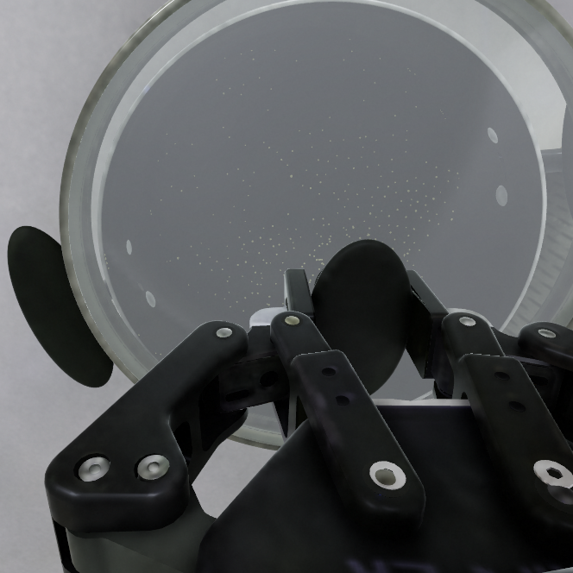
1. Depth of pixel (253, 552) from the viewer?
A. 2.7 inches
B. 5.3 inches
A
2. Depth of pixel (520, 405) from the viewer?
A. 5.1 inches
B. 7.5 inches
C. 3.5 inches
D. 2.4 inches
C
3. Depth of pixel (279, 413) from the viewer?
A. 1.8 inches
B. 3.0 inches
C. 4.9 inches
C
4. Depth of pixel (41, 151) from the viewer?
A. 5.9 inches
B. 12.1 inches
B
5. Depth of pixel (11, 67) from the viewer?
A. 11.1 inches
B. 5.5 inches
A
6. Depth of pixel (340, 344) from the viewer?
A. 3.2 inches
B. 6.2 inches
B
